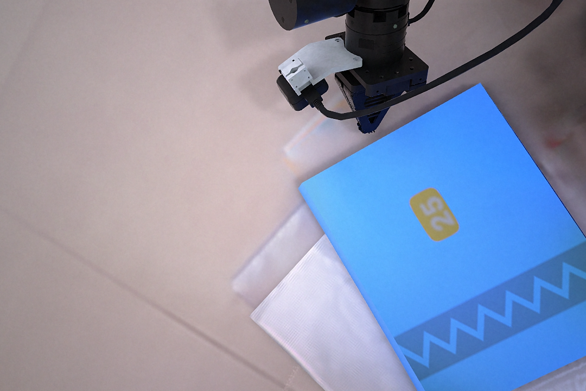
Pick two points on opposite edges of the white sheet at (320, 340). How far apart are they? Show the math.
Actual size ~ 10.8 cm
Endpoints: (292, 358), (371, 311)
Apparent size = sqrt((371 - 292)**2 + (358 - 311)**2) = 92 px
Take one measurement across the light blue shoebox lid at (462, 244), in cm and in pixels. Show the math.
Actual size ~ 29.5 cm
Endpoints: (395, 130), (540, 376)
Apparent size = sqrt((540 - 395)**2 + (376 - 130)**2) = 286 px
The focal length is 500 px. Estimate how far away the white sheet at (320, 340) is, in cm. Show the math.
Distance = focal length * actual size / apparent size = 500 * 10.8 / 92 = 58.7 cm
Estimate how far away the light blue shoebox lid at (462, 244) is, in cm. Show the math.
Distance = focal length * actual size / apparent size = 500 * 29.5 / 286 = 51.6 cm
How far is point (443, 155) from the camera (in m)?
0.542
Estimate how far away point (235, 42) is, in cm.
62.5
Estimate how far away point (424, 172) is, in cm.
54.4
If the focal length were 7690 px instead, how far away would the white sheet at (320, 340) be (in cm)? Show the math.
Distance = focal length * actual size / apparent size = 7690 * 10.8 / 92 = 902.7 cm
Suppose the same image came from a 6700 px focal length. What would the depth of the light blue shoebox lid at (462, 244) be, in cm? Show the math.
Distance = focal length * actual size / apparent size = 6700 * 29.5 / 286 = 691.1 cm
